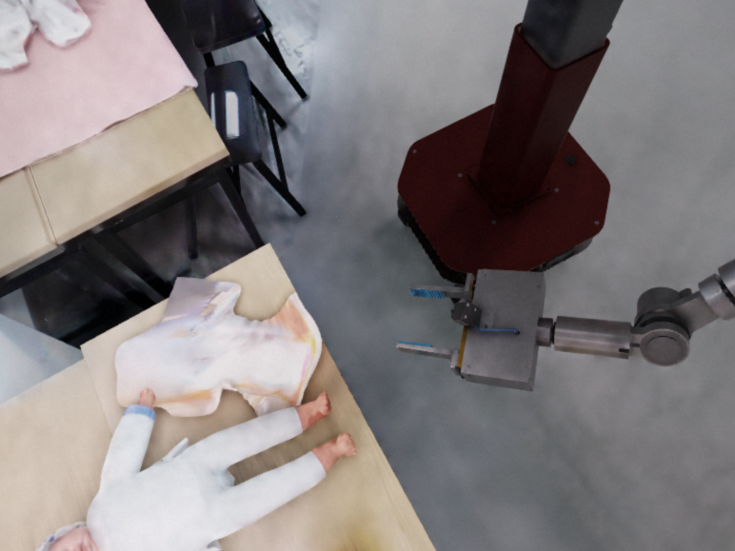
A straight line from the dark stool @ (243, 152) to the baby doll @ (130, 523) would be 1.0 m long.
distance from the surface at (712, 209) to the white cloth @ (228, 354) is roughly 1.7 m
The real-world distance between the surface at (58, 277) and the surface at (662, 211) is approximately 2.1 m.
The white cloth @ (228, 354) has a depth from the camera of 0.9 m.
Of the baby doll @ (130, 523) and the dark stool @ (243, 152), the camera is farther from the dark stool.
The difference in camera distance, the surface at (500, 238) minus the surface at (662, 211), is -0.4 m.
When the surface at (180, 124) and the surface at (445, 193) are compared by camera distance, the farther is the surface at (445, 193).
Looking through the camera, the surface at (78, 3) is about 1.3 m away.
